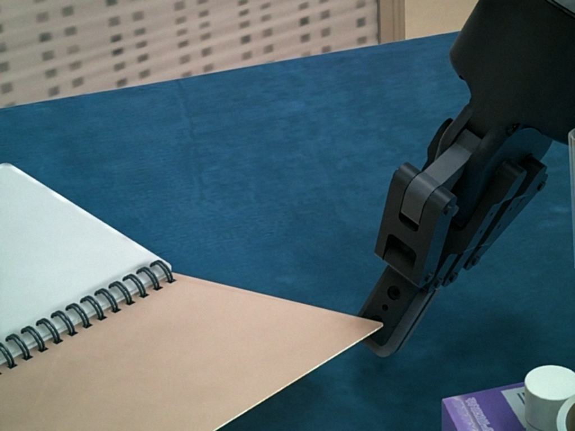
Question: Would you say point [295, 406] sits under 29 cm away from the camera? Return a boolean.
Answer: False

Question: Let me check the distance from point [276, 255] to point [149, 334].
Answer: 10.5 cm

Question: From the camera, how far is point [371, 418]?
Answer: 64.7 cm

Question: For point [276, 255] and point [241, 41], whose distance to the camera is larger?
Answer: Point [241, 41]

